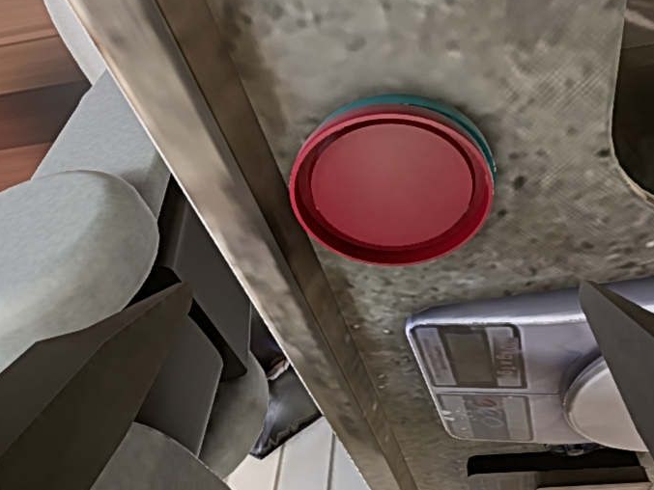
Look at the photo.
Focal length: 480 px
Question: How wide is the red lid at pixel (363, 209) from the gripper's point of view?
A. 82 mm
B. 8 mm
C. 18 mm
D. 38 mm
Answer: A.

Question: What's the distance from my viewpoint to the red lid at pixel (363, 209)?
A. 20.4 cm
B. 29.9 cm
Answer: A.

